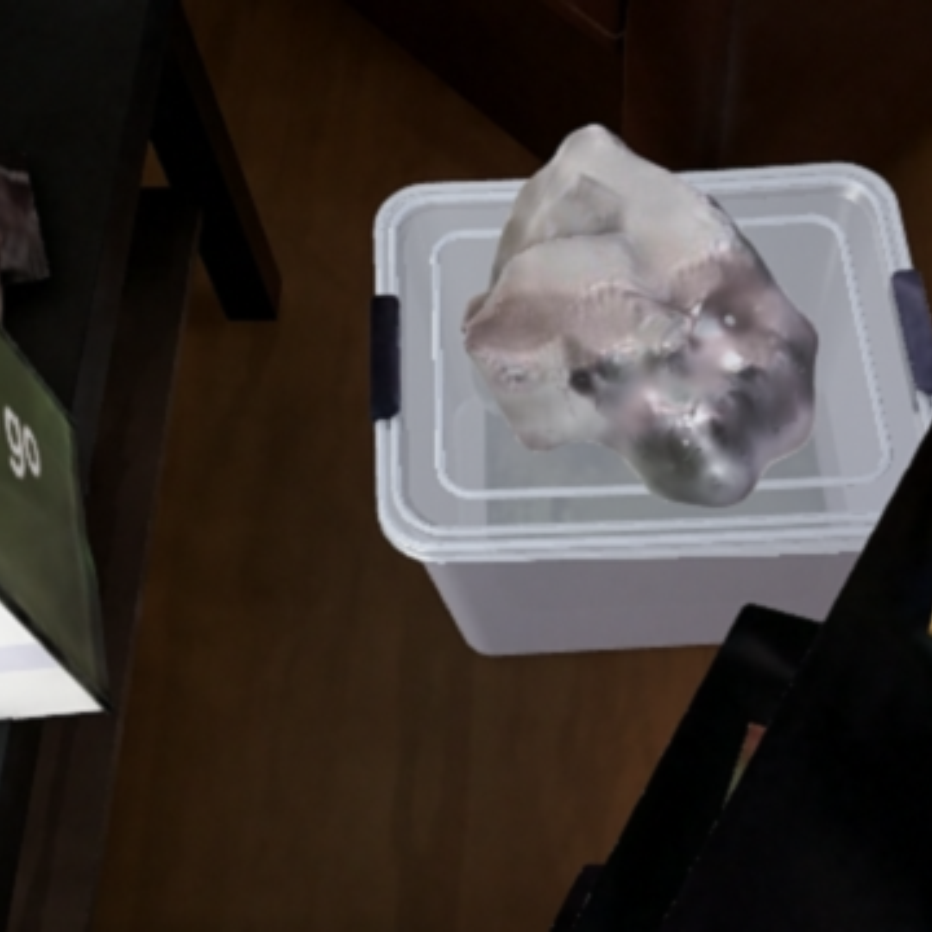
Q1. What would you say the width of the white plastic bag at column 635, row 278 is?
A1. 20.3 cm

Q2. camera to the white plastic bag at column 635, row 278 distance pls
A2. 119.6 cm

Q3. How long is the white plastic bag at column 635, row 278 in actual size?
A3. 28.4 cm

